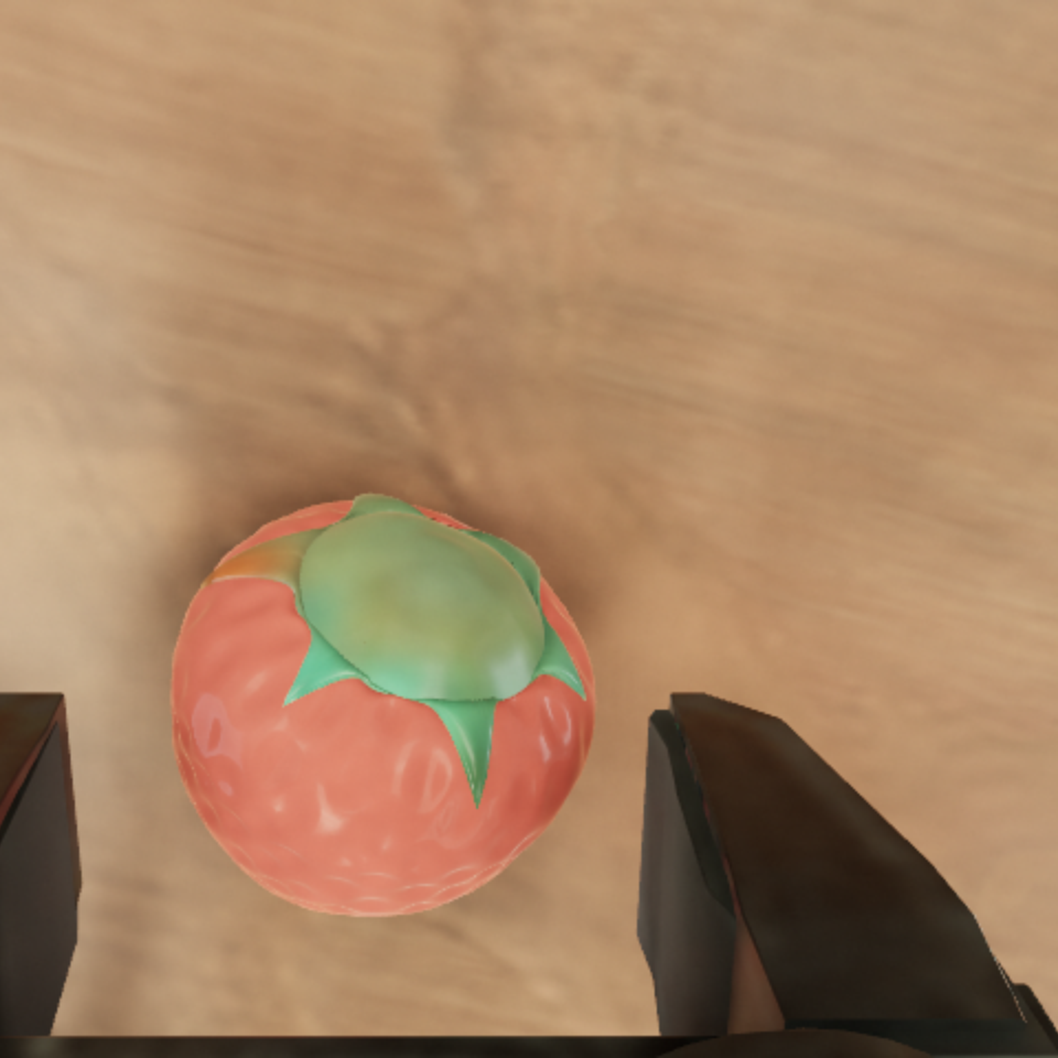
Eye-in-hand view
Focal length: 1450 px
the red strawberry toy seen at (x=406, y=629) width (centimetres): 4
